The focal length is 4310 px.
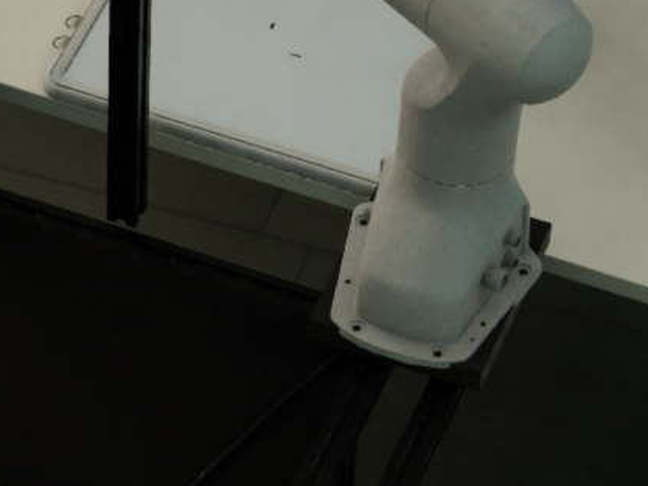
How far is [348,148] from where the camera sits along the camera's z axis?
424.4cm

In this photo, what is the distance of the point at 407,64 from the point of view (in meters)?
4.326

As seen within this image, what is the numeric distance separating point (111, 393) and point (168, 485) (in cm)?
12.1

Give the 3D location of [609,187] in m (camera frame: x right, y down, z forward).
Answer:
(0.282, -0.055, 4.245)

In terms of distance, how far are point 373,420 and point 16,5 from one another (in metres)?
0.828

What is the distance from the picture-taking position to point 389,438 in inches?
194.91

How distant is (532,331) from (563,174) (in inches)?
32.87

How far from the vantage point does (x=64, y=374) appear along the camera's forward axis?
4.017 metres

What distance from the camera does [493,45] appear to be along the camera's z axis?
3.751 metres

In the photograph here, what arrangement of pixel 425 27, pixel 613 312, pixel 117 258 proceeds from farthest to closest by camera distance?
pixel 613 312 > pixel 117 258 > pixel 425 27

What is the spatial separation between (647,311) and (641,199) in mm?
876

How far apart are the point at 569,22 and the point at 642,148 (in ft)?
1.815

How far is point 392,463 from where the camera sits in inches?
154.83

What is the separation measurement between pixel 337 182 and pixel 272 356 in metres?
0.250

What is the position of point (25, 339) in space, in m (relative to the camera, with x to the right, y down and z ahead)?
(-0.279, 0.090, 4.044)

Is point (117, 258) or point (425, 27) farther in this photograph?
point (117, 258)

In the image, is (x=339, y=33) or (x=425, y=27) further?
(x=339, y=33)

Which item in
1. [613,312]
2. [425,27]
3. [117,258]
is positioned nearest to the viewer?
[425,27]

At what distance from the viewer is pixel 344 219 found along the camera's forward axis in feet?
16.982

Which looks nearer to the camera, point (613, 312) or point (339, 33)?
point (339, 33)

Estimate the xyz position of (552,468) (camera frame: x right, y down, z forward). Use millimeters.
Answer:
(261, 258, 4933)

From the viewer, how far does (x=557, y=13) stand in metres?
3.748

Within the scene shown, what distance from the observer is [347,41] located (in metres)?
4.344
